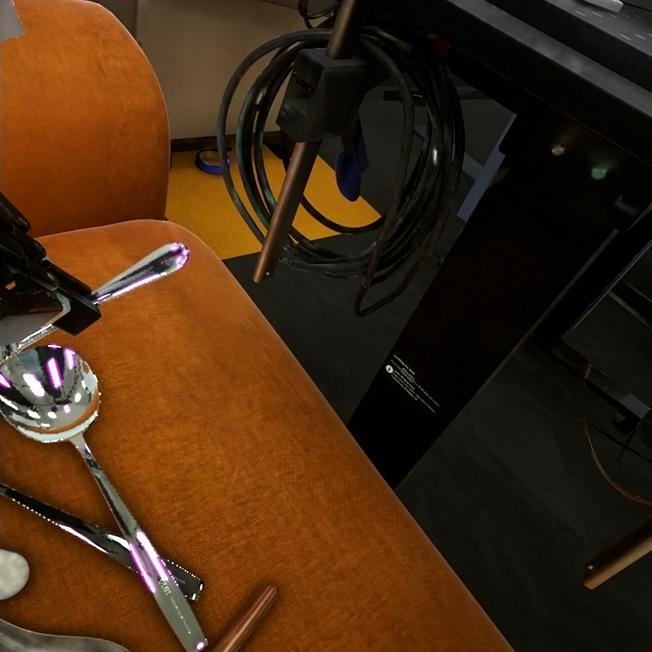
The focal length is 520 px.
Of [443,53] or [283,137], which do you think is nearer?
[443,53]

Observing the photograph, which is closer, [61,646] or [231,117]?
[61,646]

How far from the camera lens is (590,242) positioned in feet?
1.033

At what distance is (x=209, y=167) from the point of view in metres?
1.415

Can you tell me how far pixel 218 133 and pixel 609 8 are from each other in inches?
9.66

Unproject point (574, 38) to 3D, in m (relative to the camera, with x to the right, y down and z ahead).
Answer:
(0.121, -0.140, 0.253)

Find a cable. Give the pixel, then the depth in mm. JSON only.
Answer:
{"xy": [433, 238], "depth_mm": 330}

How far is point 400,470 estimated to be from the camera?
1.689 feet

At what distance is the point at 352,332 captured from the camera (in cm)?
116.5

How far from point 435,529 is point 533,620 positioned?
0.198m

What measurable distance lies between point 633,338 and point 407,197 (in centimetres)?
142.5

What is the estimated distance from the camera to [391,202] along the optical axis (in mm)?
324

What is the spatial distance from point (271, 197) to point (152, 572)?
0.268m

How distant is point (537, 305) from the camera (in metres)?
0.353

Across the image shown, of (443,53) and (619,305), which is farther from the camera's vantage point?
(619,305)

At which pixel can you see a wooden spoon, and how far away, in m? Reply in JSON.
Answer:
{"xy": [244, 622], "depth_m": 0.306}

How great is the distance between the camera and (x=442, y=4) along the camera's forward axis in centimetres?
24.7

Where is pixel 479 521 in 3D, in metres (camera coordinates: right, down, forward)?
(0.274, 0.349, 0.928)

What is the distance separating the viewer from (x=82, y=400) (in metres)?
0.373

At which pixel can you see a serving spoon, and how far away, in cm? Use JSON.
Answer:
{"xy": [49, 407], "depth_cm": 36.8}
